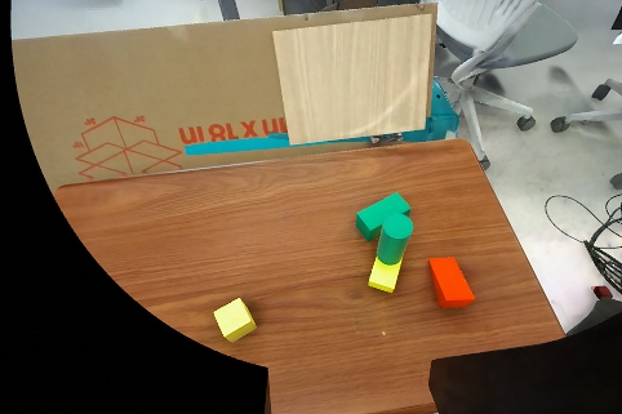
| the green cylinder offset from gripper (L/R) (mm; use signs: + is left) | -60 |
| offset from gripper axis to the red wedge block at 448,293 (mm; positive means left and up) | -125, -81 |
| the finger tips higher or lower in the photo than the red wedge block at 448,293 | lower |
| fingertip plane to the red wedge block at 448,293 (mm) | 206 |
